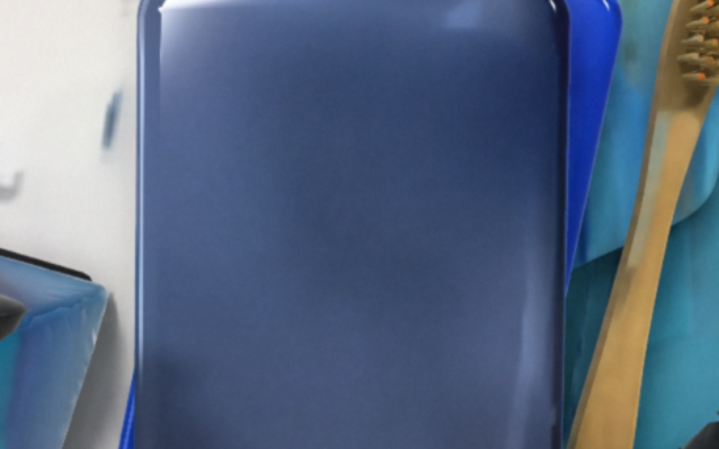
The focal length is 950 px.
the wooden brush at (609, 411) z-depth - 7.2 inches
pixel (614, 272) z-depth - 7.7 inches
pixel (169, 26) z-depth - 6.4 inches
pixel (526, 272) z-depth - 6.5 inches
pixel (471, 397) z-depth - 6.5 inches
